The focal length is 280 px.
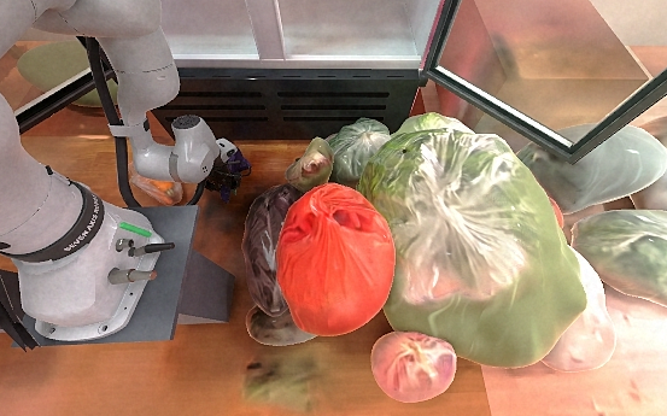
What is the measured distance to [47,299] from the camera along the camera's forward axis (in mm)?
411

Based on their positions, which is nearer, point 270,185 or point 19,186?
point 19,186

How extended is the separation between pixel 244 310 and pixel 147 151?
53.0cm

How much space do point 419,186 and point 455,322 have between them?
0.314m

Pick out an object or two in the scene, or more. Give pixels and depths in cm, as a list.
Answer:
- small vegetable bag (310, 165): 77.5 cm
- small pink bag (398, 355): 62.0 cm
- large green bag (467, 285): 57.1 cm
- red plastic bag (323, 240): 60.4 cm

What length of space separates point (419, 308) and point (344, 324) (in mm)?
169

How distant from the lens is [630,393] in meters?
0.789

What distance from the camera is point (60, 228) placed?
37.8cm

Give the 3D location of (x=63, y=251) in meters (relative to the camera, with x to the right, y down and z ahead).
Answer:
(-0.364, 0.057, 0.395)

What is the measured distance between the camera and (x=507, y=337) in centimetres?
60.4

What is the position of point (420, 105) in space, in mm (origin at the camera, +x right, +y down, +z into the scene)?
(406, -475, 1255)

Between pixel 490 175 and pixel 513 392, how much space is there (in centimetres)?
65.2

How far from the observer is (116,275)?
443 mm

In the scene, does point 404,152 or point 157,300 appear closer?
point 157,300

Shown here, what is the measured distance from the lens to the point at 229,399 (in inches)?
31.42

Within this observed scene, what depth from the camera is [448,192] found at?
593 mm

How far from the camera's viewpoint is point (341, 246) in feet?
1.940

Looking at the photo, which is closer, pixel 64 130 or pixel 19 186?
pixel 19 186
